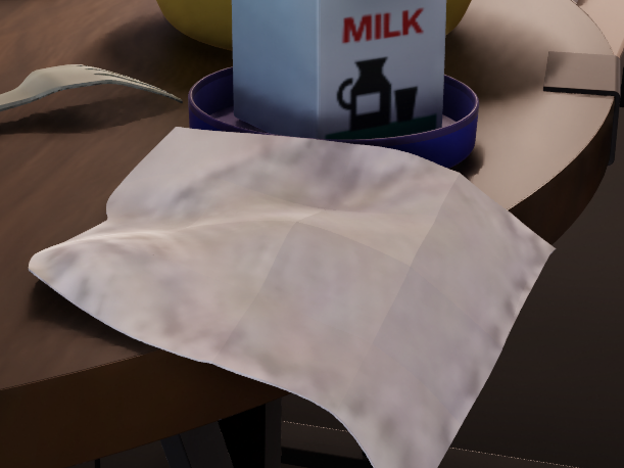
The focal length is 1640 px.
- depth reading for pixel (x=313, y=291): 41.1 centimetres.
- camera depth of the white napkin at (x=327, y=232): 42.6 centimetres.
- 3D distance between the white fork at (x=79, y=73) and the white napkin at (x=327, y=232): 15.9 centimetres.
